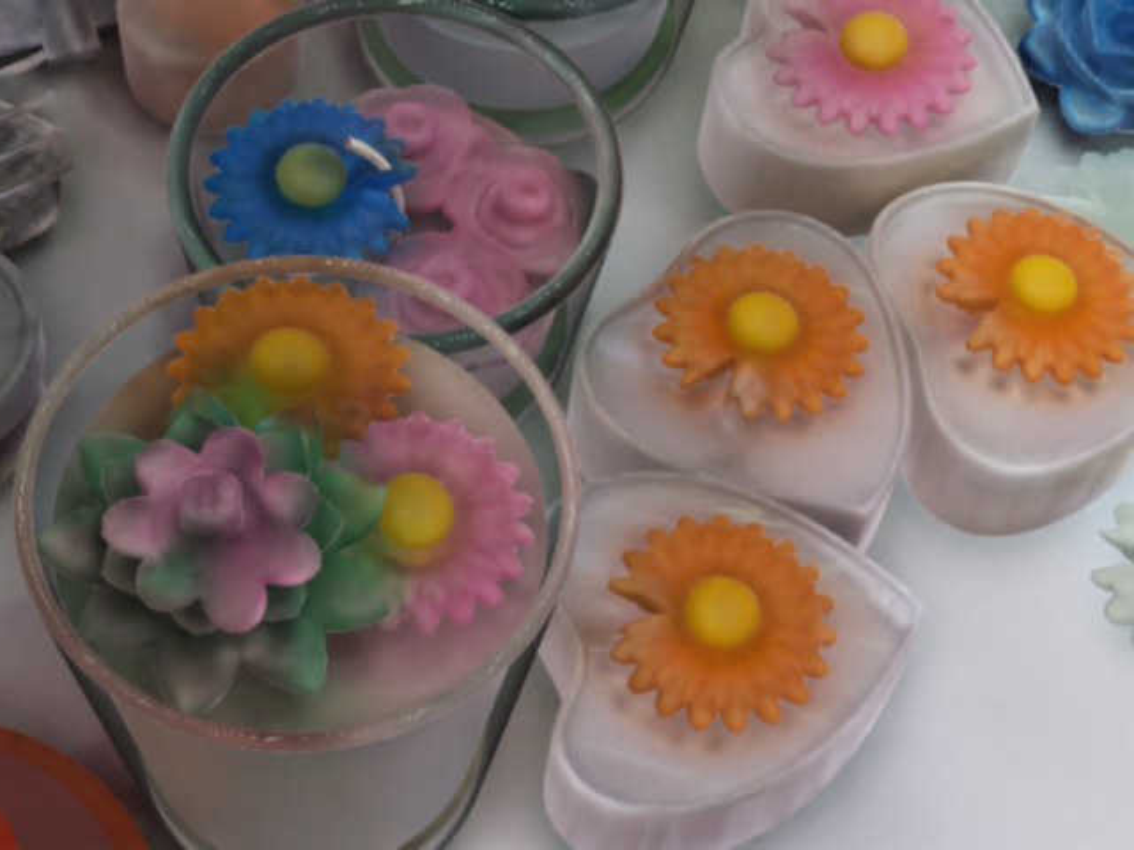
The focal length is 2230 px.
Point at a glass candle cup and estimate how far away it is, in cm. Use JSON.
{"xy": [266, 530], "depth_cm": 20.7}
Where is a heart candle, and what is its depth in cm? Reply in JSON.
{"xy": [748, 376], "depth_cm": 28.4}
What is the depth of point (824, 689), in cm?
26.7
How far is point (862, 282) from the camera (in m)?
0.30
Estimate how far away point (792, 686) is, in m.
0.26
